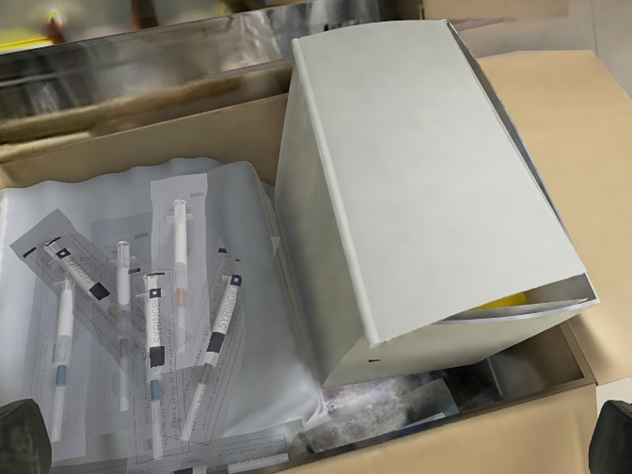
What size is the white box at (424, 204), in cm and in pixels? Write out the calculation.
True span: about 23.4 cm
Opposite edges: (378, 22), (465, 364)
Apparent span = sqrt((465 - 378)^2 + (364 - 22)^2) = 353 px
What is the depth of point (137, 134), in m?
0.40
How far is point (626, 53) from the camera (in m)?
0.47
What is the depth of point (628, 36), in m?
0.45
